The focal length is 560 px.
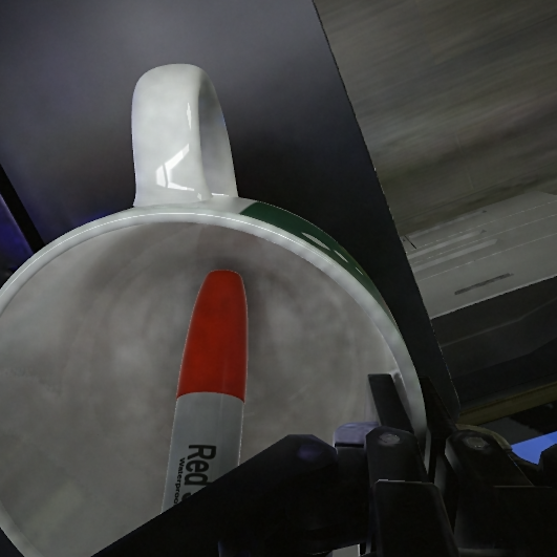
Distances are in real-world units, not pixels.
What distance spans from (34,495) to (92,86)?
16.8 centimetres

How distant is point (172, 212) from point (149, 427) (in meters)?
0.12

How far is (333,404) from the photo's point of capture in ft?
0.70

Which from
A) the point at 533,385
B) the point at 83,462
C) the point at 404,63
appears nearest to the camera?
the point at 83,462

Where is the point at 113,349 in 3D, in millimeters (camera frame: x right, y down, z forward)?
(-63, 27, 214)

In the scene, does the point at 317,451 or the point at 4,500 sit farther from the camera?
the point at 4,500

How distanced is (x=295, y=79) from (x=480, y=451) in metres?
0.17

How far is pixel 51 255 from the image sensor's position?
13.3cm

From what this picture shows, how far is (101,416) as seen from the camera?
206 millimetres

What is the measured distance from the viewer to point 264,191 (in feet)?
0.83

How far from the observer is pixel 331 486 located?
115 millimetres

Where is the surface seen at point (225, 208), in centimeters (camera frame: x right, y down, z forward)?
(-1.3, -1.6, 13.3)

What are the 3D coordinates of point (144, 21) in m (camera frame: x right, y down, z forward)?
(-0.056, -0.107, 0.238)

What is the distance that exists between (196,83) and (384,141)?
4.053 feet

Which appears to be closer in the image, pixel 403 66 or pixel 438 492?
pixel 438 492

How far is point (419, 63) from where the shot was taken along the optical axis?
50.09 inches

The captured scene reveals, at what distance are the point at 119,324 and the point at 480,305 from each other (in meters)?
0.60

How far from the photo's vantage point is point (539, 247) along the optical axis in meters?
0.84

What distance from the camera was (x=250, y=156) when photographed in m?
0.25

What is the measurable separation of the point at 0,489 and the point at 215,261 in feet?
0.34

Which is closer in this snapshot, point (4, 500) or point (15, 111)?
point (4, 500)

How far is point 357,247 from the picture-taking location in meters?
0.26

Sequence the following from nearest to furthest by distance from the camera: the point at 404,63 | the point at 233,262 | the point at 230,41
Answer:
the point at 233,262, the point at 230,41, the point at 404,63
